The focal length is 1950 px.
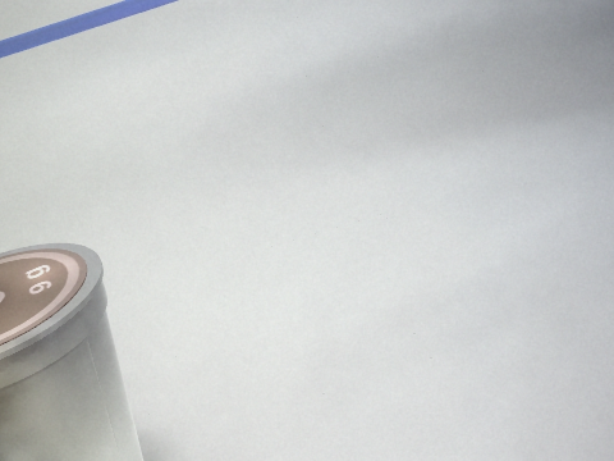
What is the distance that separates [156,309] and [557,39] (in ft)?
0.484

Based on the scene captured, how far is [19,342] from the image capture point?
0.320 metres

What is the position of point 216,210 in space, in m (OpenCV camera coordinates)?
(-0.022, -0.005, 0.482)

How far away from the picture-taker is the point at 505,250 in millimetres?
410

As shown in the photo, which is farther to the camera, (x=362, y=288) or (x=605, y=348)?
(x=362, y=288)

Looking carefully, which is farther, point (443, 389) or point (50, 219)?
point (50, 219)

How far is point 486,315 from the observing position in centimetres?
38.5

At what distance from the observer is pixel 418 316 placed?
1.293ft

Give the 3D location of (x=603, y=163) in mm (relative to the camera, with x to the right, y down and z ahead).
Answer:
(66, -15, 437)

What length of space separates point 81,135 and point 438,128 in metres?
0.130

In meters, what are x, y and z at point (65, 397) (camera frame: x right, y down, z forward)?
(-0.041, 0.028, 0.328)

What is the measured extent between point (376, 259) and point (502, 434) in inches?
3.60

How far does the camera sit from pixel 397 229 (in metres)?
0.437

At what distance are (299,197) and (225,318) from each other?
0.060 meters

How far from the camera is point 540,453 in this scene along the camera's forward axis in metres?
0.332

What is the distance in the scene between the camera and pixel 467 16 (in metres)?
0.563

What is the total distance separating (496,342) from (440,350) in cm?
1.1

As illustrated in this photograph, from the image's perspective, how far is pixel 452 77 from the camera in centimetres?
51.9

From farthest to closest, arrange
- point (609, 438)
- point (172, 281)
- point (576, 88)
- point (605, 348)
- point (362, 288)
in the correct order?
point (576, 88), point (172, 281), point (362, 288), point (605, 348), point (609, 438)

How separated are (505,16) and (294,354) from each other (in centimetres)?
18.8

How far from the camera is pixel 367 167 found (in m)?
0.478

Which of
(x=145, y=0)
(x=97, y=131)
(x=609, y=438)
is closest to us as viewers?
(x=609, y=438)

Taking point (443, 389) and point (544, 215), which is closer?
point (443, 389)
